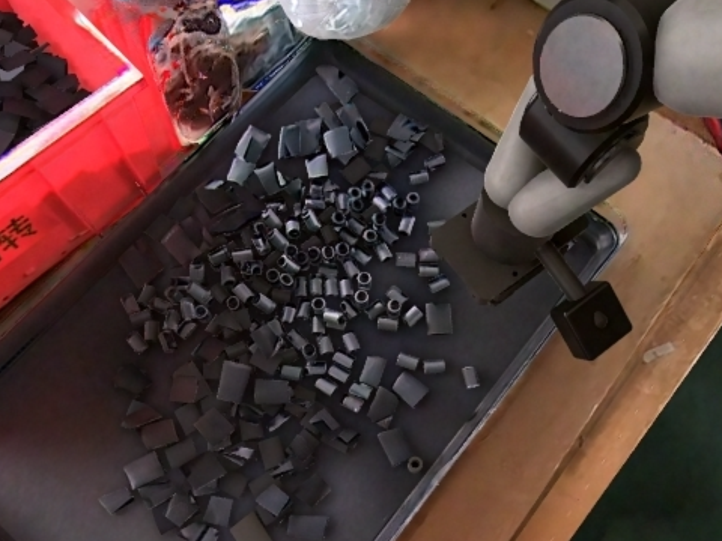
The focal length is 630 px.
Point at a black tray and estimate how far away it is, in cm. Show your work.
Location: (5, 489)
Endpoints: (115, 225), (410, 520)
Span in pixels = √((410 - 115)² + (520 - 225)²) = 417 px
True span ≈ 40.4 cm
Depth = focal length × true span / span in pixels = 630 × 40.4 / 417 = 61.0 cm
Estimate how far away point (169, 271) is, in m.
0.632
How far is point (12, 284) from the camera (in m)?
0.612
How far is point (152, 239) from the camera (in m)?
0.642
